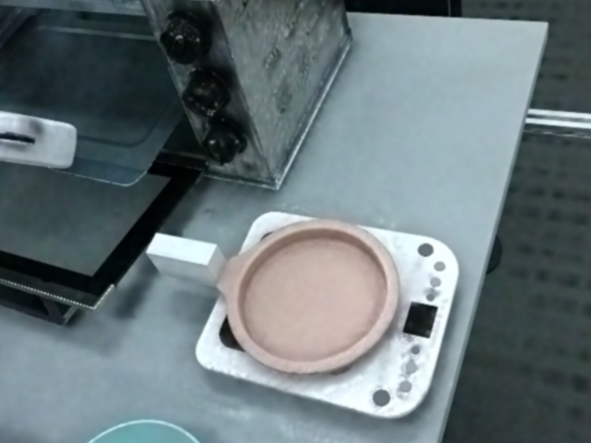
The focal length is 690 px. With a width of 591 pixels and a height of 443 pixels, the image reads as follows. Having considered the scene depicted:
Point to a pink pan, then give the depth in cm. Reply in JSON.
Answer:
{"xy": [339, 278], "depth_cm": 54.7}

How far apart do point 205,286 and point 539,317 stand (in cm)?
102.3

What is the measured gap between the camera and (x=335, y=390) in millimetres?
497

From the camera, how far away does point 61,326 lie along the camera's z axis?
0.63 meters

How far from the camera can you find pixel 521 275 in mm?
1510

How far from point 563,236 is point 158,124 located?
117.0 cm

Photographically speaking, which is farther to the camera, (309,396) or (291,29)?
(291,29)

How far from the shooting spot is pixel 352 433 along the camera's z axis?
51.0cm

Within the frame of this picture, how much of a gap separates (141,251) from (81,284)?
0.189 feet

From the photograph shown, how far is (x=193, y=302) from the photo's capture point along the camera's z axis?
60.9 cm

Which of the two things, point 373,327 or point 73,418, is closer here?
point 373,327

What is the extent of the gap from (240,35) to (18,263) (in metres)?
0.28

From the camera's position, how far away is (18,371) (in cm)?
60.8

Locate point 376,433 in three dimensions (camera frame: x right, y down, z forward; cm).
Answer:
(5.9, 15.4, 50.6)

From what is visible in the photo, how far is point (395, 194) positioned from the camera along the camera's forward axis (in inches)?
24.78

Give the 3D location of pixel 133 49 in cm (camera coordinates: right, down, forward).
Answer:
(-16.7, -17.8, 70.6)

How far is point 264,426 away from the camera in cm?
52.8

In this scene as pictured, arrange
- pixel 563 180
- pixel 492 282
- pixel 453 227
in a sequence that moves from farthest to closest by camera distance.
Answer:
pixel 563 180, pixel 492 282, pixel 453 227
